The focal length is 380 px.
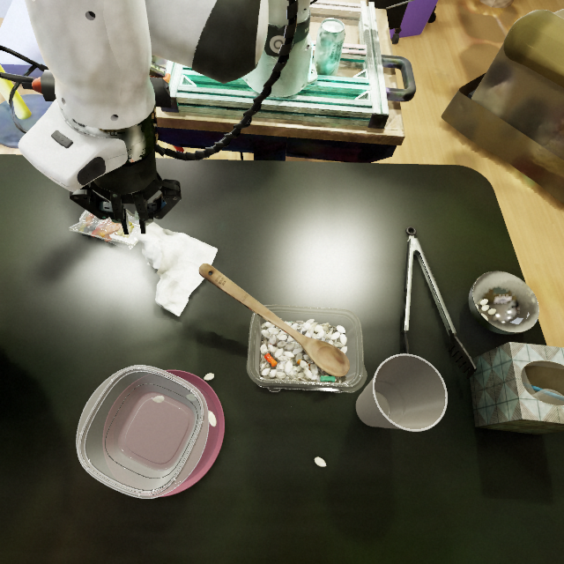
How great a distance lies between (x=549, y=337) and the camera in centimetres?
152.2

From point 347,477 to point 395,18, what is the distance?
1.208 meters

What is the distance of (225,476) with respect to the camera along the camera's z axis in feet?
1.917

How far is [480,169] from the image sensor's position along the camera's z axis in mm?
1893

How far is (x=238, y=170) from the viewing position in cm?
84.9

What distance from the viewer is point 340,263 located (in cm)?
76.2

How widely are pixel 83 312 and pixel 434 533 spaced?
0.685 m

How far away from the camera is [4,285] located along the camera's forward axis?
2.279 ft

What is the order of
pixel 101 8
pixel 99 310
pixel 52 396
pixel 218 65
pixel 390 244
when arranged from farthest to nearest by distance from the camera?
pixel 390 244
pixel 99 310
pixel 52 396
pixel 218 65
pixel 101 8

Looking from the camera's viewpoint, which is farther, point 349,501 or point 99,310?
point 99,310

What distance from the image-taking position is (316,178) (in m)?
0.854

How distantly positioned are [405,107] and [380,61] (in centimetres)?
129.4

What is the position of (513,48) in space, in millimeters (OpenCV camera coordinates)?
(943, -954, 1534)

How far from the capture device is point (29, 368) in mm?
634

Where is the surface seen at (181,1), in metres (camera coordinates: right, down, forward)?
(-0.085, -0.239, 0.320)

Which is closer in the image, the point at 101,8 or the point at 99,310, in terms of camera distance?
the point at 101,8

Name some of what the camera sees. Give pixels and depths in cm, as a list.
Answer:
- clear empty plastic container (153, 395): 62.1 cm
- round bowl (492, 285): 73.6 cm
- white crumpled paper towel (166, 250): 71.2 cm
- tall plastic cup (386, 397): 64.8 cm
- brown wooden spoon (322, 354): 63.6 cm

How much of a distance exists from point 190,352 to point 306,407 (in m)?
0.222
